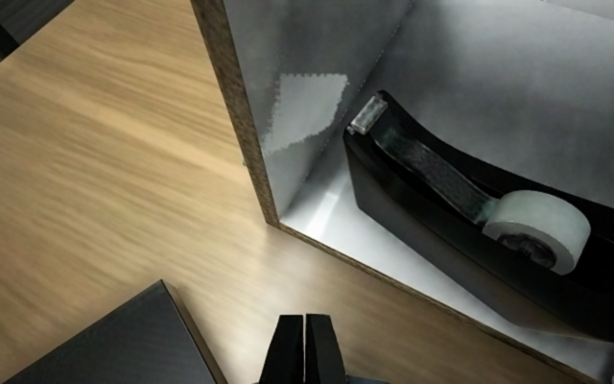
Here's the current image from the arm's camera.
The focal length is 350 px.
| the black tape dispenser located at <508, 220> from gripper fingertips | 11.3 cm. |
| left or right from the gripper to the point at <607, 98> | Right. |
| closer to gripper tips (the point at <161, 106>, the point at <378, 98>) | The point at <378, 98>. |
| fingertip plane to the point at <607, 98> | 17.6 cm. |
